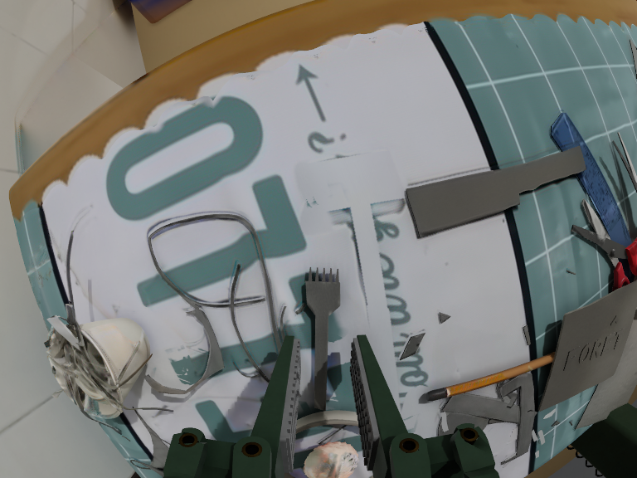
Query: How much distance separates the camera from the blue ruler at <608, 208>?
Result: 0.159 metres
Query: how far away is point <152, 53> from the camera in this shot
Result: 0.934 metres
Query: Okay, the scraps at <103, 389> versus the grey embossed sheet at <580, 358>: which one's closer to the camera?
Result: the scraps
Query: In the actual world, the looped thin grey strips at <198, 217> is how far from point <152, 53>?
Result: 1.268 metres
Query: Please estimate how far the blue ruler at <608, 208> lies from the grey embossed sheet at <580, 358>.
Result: 0.126 metres
